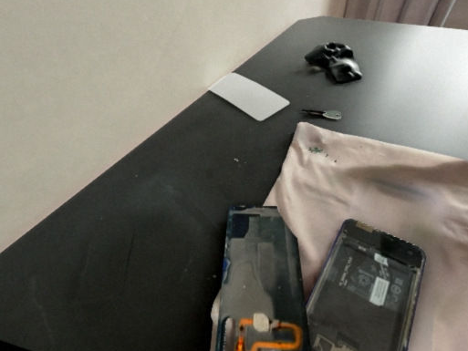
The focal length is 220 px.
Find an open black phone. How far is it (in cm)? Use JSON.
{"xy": [375, 304], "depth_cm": 17.9}
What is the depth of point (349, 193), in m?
0.253
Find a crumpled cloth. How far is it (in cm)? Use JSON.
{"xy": [329, 58], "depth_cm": 42.5}
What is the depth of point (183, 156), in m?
0.315
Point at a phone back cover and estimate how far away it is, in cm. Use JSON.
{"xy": [260, 342], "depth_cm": 16.6}
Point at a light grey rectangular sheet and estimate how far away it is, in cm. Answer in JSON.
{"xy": [260, 103], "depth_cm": 37.6}
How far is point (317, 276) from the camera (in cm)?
19.8
